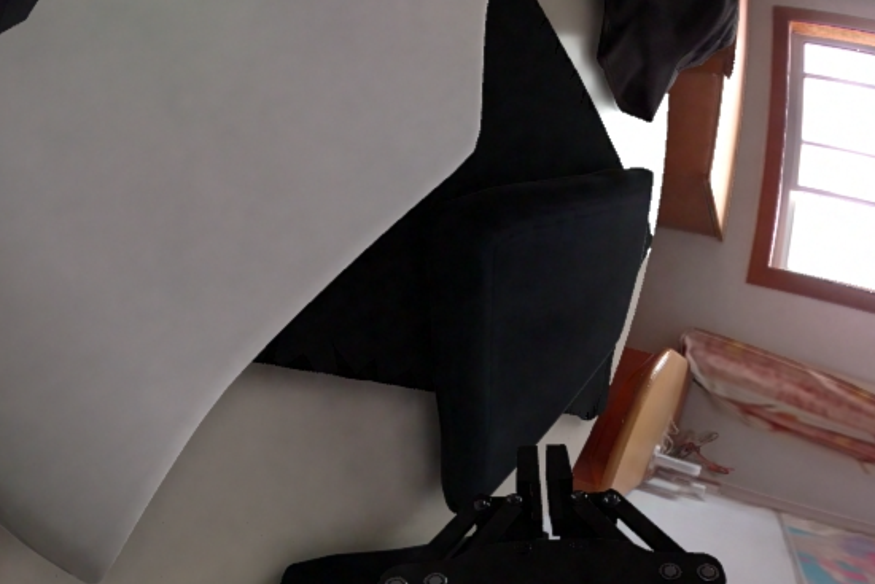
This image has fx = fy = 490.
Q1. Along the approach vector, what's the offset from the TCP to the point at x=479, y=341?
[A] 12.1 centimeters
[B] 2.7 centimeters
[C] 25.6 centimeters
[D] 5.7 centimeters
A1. D

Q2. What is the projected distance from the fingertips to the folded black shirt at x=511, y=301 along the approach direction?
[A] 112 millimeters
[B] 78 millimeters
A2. B

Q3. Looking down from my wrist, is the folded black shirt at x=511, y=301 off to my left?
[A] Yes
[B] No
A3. A

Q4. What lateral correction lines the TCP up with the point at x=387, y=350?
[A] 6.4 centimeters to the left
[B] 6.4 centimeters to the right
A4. A

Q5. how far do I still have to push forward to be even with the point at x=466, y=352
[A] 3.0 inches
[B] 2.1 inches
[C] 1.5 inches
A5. B

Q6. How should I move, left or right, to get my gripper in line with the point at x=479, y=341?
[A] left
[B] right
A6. A

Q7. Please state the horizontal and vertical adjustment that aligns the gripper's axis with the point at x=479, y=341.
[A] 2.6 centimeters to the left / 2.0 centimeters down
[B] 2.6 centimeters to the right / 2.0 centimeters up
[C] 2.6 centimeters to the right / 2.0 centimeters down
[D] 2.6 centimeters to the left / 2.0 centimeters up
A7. D

